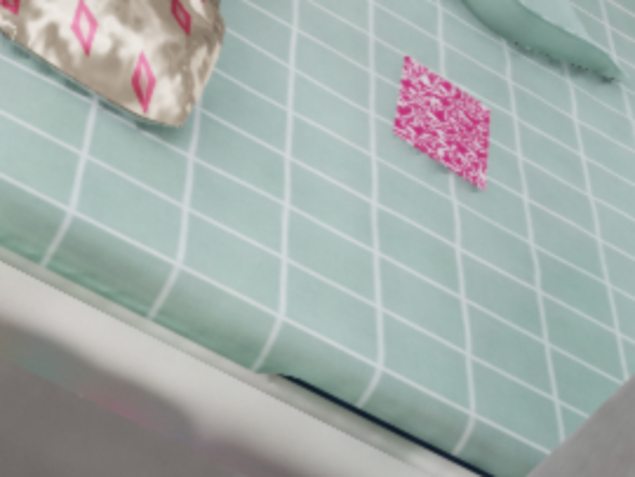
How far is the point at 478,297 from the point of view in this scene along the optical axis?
2.487 feet

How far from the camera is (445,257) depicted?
2.515 feet

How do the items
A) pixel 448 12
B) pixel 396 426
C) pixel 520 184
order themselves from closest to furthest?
pixel 396 426, pixel 520 184, pixel 448 12

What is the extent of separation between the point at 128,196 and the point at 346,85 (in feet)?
0.678

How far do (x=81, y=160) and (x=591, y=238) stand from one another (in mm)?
317

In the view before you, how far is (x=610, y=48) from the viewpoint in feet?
3.532

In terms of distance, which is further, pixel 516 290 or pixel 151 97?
pixel 516 290

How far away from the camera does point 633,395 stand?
13.74 inches

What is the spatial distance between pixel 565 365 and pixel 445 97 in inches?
7.29

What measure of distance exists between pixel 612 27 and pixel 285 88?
1.252ft

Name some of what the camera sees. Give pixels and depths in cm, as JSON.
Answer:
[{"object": "shiny patterned pouch", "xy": [114, 38], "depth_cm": 68.9}, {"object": "light green dustpan", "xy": [523, 17], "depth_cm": 97.3}]

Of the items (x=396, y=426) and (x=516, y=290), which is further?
(x=516, y=290)

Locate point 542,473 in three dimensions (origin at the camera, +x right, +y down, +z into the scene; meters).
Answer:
(0.049, 0.052, 0.369)

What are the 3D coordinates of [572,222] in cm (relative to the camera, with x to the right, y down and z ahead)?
(13.1, -0.9, 86.7)

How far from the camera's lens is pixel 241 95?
0.764 metres

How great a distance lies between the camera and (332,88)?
32.37 inches

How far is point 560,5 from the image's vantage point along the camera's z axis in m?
1.072

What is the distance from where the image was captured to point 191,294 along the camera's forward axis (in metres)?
0.640
